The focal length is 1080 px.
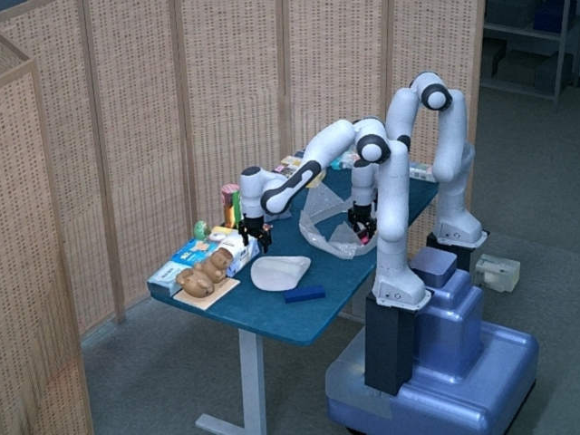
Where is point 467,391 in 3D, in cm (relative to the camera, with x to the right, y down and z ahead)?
(70.1, 68.7, 427.8)

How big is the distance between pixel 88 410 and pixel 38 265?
0.793 meters

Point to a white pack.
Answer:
[263, 273]

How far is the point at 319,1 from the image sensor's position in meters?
5.040

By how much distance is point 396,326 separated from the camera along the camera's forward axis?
4.083 m

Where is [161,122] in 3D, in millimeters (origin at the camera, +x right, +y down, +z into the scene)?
(-604, -446, 5098)

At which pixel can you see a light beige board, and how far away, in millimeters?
(222,290), 4141 millimeters

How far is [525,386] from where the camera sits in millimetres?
4488

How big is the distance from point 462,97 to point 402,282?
2.472ft

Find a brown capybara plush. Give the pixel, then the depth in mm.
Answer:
(217, 269), 4118 mm

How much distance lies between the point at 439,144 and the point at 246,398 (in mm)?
1294

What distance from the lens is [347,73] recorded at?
5231 mm

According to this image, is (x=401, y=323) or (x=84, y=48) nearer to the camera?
(x=401, y=323)

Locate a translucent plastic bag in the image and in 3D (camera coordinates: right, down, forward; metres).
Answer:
(349, 241), at (0.236, 0.096, 4.309)

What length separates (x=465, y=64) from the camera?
16.273ft

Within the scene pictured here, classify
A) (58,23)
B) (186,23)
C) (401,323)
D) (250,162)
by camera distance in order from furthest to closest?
(250,162), (186,23), (58,23), (401,323)

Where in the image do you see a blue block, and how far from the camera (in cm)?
(288, 295), 406.7 cm

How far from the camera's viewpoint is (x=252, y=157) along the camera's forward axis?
5.406 meters

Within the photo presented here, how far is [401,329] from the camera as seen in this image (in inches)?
161.99

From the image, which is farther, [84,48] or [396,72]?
[396,72]

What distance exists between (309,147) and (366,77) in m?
1.546

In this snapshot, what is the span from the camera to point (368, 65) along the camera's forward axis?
5.212 meters
